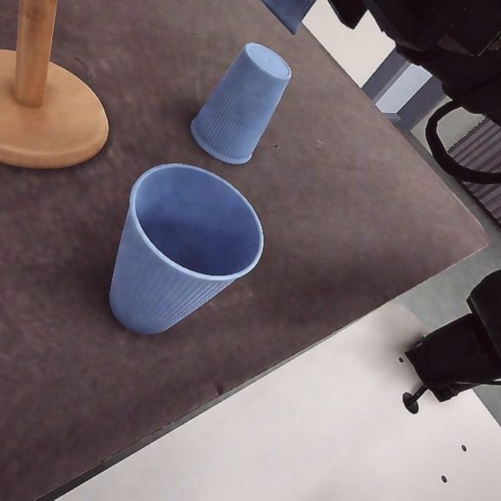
What's the grasp width for the blue cup at (179, 221)? Reply in plain English.
Something like 7.7cm.
Work out how far the blue cup at (179, 221) is from the camera's viewpoint. Reply in plain English.
Approximately 27.1cm.
What's the range from the camera to the wooden cup rack? Reply in plain English.
Roughly 31.9cm.
